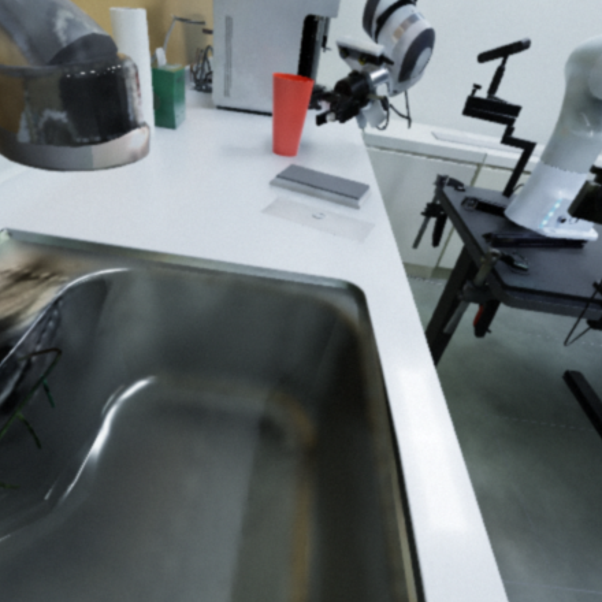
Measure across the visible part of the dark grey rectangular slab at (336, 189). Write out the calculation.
Actual size ≈ 17.0 cm
Edges: (279, 173), (368, 198)
Size in pixels = √((368 - 279)² + (198 - 173)²) = 92 px
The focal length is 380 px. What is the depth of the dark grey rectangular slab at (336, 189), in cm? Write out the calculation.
Depth = focal length × actual size / size in pixels = 380 × 17.0 / 92 = 70.2 cm
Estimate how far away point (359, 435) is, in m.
0.370
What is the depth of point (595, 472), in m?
1.362
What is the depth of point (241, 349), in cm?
54.5
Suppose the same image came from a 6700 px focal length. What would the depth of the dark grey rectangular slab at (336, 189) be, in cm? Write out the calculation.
Depth = focal length × actual size / size in pixels = 6700 × 17.0 / 92 = 1238.0 cm
